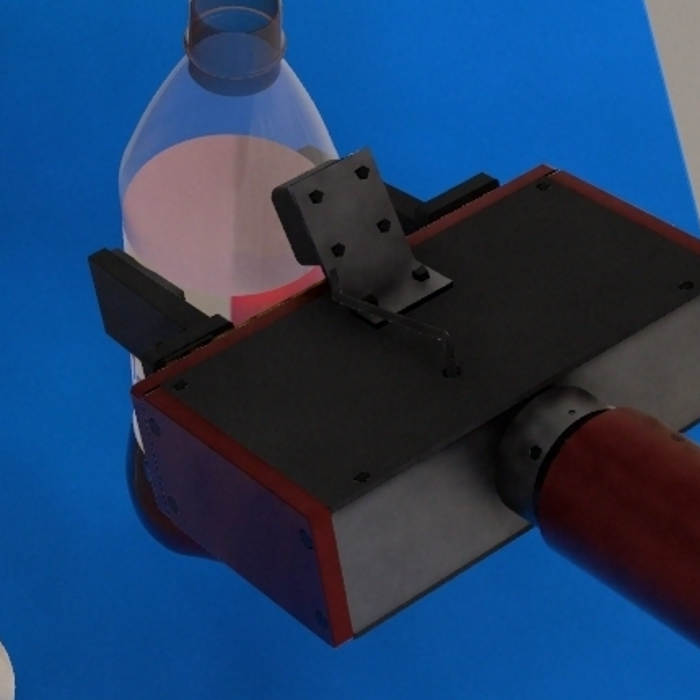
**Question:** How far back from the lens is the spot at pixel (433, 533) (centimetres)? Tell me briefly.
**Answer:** Around 62.2 centimeters.

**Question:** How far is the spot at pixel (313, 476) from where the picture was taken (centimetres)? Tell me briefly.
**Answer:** Roughly 60.6 centimeters.

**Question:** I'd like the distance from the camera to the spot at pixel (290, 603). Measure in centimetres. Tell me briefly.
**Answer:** About 62.7 centimeters.

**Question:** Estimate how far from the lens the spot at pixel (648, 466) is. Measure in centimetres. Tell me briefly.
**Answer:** The spot at pixel (648, 466) sits about 59.2 centimeters away.

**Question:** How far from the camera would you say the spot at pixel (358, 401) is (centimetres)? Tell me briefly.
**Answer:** 63.0 centimeters or so.

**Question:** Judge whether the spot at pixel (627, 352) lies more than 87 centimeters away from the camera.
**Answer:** no

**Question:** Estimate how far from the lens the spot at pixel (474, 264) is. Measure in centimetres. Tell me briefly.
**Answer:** The depth is 67.5 centimeters.

